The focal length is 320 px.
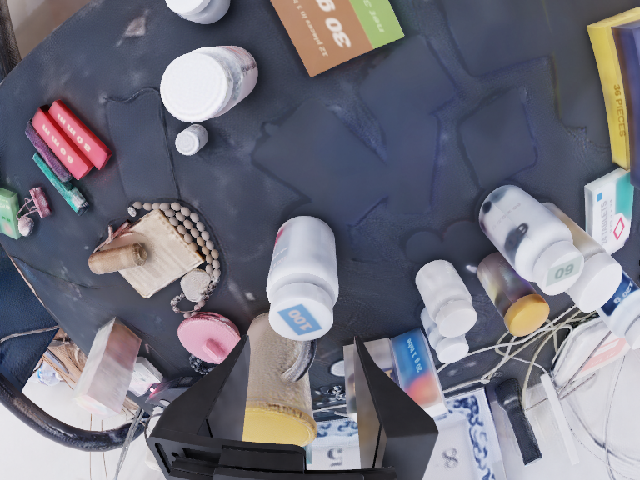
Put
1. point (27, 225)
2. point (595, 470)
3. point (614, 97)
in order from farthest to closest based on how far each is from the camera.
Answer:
point (595, 470), point (27, 225), point (614, 97)

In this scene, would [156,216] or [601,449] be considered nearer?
[156,216]

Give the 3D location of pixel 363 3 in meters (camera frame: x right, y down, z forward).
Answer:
(0.029, -0.157, 0.170)

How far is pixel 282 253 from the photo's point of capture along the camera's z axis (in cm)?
22.0

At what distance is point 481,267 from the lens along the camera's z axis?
11.05 inches

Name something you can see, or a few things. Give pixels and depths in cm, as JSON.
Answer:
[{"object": "off-white pendant", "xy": [193, 289], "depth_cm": 29.6}, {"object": "white pill bottle", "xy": [517, 212], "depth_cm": 21.1}, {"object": "red rectangular block", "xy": [58, 146], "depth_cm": 20.3}]

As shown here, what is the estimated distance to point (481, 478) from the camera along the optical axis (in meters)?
0.33

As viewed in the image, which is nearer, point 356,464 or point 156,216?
point 156,216

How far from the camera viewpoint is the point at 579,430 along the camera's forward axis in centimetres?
34.5

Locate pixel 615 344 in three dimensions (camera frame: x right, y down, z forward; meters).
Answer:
(0.485, 0.172, 0.341)

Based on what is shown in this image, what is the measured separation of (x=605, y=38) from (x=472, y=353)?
1.255 ft

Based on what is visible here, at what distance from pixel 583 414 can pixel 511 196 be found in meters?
0.48

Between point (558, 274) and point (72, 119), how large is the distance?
0.39 meters

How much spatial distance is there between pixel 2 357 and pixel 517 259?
63.0 centimetres

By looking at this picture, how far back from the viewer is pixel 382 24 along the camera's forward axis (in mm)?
177

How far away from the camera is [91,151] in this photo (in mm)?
214

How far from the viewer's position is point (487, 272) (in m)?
0.27

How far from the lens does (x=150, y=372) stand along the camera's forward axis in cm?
36.5
